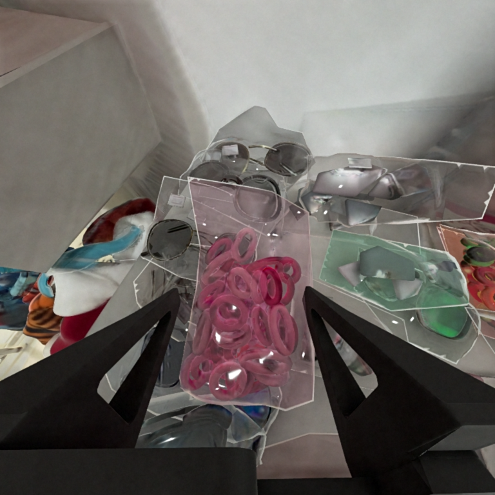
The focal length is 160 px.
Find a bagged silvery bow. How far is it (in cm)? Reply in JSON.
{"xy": [428, 184], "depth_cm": 13.4}
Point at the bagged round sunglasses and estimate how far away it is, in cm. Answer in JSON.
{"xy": [286, 151], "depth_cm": 16.9}
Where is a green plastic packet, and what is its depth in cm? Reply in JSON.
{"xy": [396, 263], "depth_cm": 13.5}
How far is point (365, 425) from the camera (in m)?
0.059
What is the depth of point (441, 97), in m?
0.132
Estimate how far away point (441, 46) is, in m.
0.112
